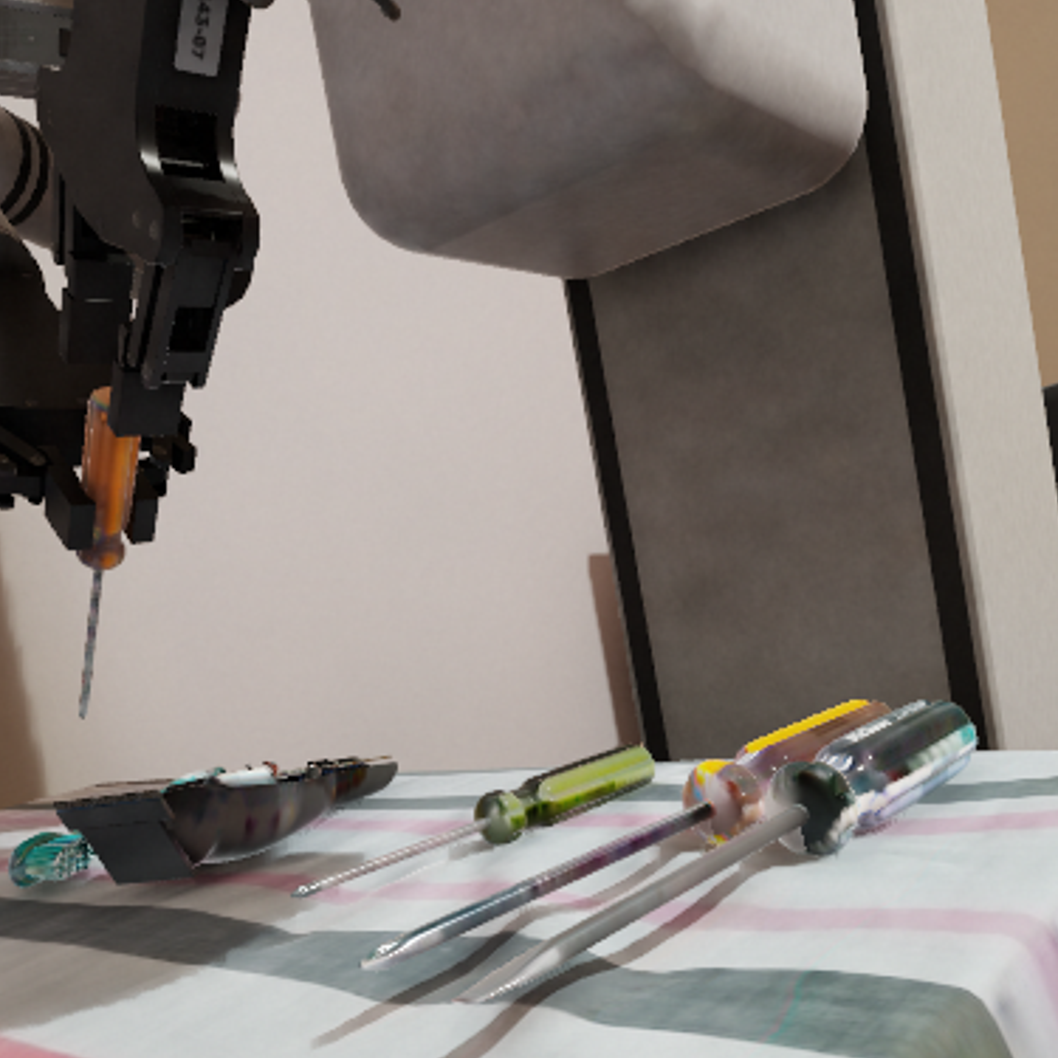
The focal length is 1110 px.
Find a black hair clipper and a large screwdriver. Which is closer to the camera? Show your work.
Black hair clipper: at (286, 805), depth ≈ 37.2 cm
Large screwdriver: at (709, 785), depth ≈ 26.7 cm
Compare the depths: 26.7 < 37.2
Closer: large screwdriver
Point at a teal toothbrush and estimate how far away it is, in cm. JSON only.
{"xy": [35, 856], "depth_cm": 37.0}
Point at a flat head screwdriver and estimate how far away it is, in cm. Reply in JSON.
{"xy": [799, 794], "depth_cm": 24.6}
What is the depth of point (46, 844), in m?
0.377
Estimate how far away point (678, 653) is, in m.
0.647
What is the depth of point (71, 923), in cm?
31.4
